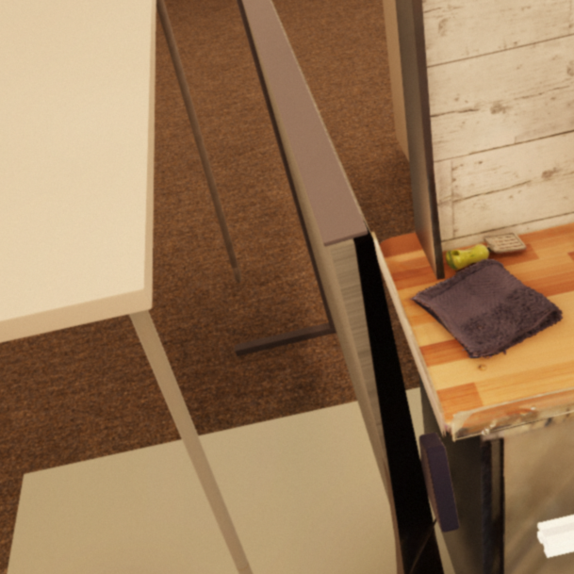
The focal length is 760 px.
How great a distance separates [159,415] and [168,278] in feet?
1.39

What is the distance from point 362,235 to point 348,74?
2041mm

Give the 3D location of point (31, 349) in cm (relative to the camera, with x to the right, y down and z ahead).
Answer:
(-56.9, 13.9, 169.0)

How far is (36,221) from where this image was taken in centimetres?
66.6

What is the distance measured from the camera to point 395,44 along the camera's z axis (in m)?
1.75

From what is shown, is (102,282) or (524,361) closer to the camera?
(102,282)

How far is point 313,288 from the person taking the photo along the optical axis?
1676 millimetres

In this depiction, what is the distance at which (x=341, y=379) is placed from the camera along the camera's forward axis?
4.790 ft

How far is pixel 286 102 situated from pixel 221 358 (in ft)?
3.11

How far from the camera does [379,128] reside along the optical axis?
2.15 m

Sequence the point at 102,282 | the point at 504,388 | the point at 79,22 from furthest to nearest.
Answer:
the point at 79,22 → the point at 504,388 → the point at 102,282

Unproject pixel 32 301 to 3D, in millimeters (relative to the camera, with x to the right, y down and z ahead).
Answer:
(-194, 11, 579)

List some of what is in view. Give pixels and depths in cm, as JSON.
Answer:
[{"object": "purple cloth", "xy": [482, 328], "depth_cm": 75.8}]

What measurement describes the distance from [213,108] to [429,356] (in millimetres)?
1838

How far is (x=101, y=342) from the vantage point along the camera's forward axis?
1665 mm

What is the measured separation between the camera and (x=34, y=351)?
5.524ft

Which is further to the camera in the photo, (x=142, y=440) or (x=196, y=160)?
(x=196, y=160)

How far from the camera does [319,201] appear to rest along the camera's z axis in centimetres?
55.0
